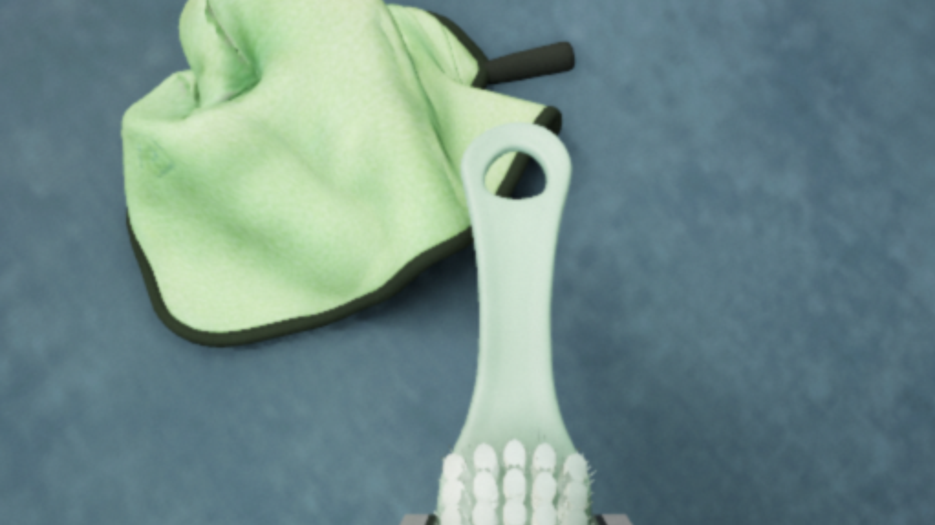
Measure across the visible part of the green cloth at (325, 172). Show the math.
Actual size ≈ 15.8 cm
Edges: (267, 340), (384, 2)
Size in the image = √((384 - 267)² + (340 - 2)²) = 358 px
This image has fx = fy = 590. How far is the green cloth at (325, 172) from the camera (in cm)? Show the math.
Distance from the camera = focal length · actual size / size in the image = 590 · 15.8 / 358 = 26.0 cm
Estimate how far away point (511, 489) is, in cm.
12.3
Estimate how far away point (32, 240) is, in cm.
30.1
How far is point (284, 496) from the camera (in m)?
0.26
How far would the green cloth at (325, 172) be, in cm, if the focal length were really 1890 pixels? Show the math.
Distance from the camera = focal length · actual size / size in the image = 1890 · 15.8 / 358 = 83.4 cm
